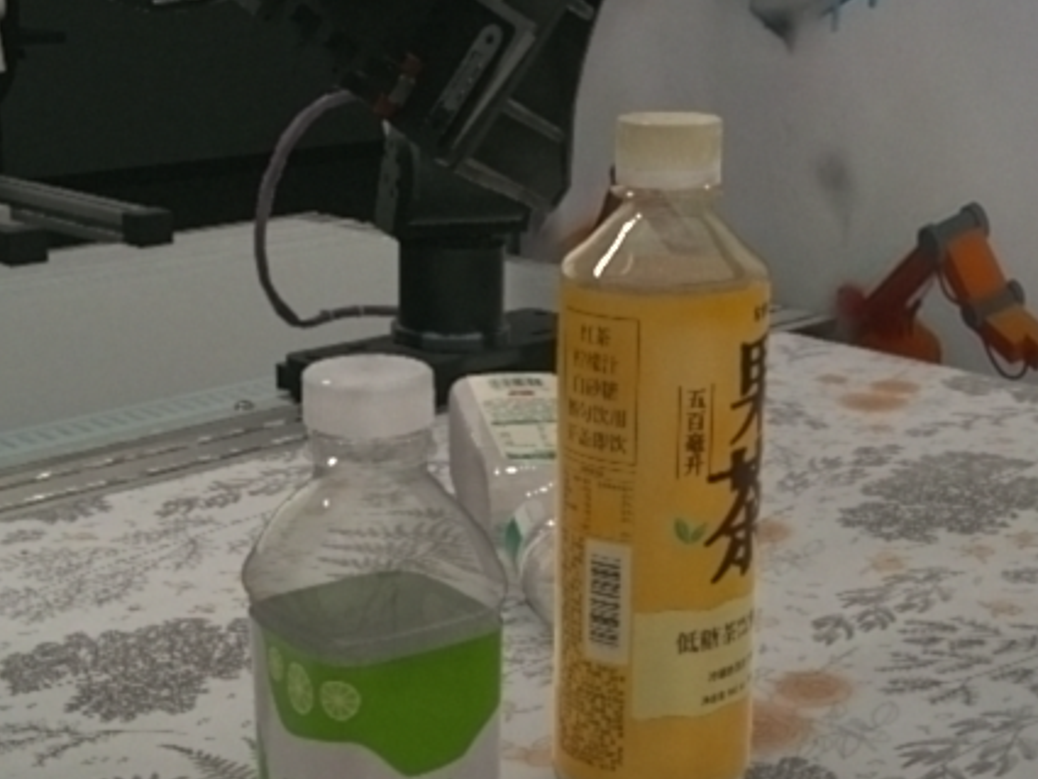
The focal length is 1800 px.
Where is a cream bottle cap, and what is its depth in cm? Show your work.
Pixel: (680, 133)
Edges: (615, 141), (720, 141)
Apparent span = 720 - 615 = 105 px
Actual span ≈ 3.0 cm
Depth = focal length × actual span / apparent span = 1800 × 3.0 / 105 = 51.4 cm
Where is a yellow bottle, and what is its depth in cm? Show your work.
Pixel: (648, 474)
Edges: (557, 490), (761, 496)
Apparent span = √((761 - 557)² + (496 - 490)²) = 204 px
Actual span ≈ 6.2 cm
Depth = focal length × actual span / apparent span = 1800 × 6.2 / 204 = 54.7 cm
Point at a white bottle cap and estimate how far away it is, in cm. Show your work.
Pixel: (333, 391)
Edges: (302, 395), (432, 395)
Apparent span = 432 - 302 = 130 px
Actual span ≈ 3.2 cm
Depth = focal length × actual span / apparent span = 1800 × 3.2 / 130 = 44.3 cm
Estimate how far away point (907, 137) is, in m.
1.18
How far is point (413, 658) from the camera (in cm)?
44.9
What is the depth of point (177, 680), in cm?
66.8
